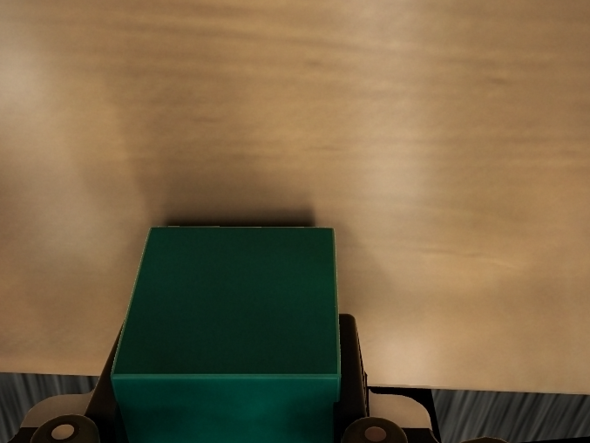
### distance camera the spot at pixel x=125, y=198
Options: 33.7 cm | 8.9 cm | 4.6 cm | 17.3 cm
17.3 cm

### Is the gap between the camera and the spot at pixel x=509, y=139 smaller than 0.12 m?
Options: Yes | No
No

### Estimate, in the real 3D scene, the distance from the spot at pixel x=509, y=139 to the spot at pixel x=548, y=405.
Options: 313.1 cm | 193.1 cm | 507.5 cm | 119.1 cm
193.1 cm

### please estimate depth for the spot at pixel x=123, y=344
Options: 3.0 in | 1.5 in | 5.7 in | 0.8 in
5.7 in

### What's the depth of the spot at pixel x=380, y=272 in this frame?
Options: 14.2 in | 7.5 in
7.5 in

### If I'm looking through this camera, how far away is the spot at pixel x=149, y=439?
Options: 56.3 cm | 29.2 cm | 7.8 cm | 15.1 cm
15.1 cm

